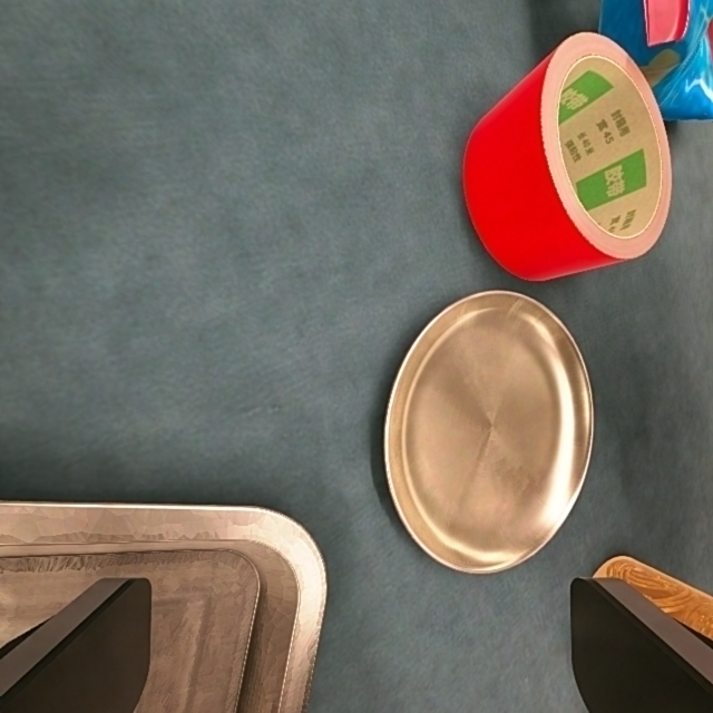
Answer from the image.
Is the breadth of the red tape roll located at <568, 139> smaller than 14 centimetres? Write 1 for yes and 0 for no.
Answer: 1
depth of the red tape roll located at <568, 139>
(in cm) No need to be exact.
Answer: Looks like 18 centimetres.
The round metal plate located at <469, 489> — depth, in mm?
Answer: About 159 millimetres from the camera.
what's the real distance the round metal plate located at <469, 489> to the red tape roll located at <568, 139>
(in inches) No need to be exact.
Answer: ~8 inches
